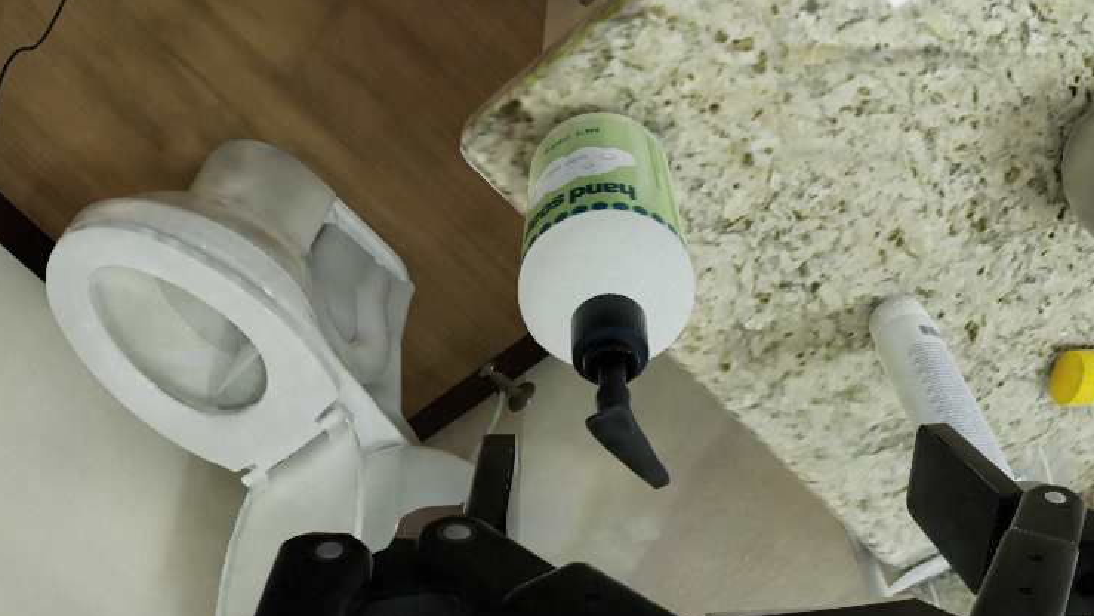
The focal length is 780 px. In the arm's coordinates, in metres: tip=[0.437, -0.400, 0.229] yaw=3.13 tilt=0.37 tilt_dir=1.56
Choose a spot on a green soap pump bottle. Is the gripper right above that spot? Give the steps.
Green soap pump bottle: pixel (619, 179)
Spot straight below the gripper: (635, 86)
Gap right in the picture: about -0.012 m
Gap up in the picture: about -0.010 m
Picture right, in the arm's axes = (cos(yaw), sin(yaw)) = (cos(3.13), sin(3.13)) = (-1.000, 0.012)
Picture up, in the arm's axes = (-sin(yaw), cos(yaw)) = (-0.012, -1.000)
Move = gap right * picture right + gap up * picture up = -0.012 * (-1.000, 0.012) + (-0.010) * (-0.012, -1.000) = (0.012, 0.010) m
New position = tip + move = (0.437, -0.400) + (0.012, 0.010) = (0.449, -0.390) m
Length of the move = sqrt(0.012^2 + 0.010^2) = 0.016 m
Lined up (within 0.02 m)? 0.016 < 0.02, so yes
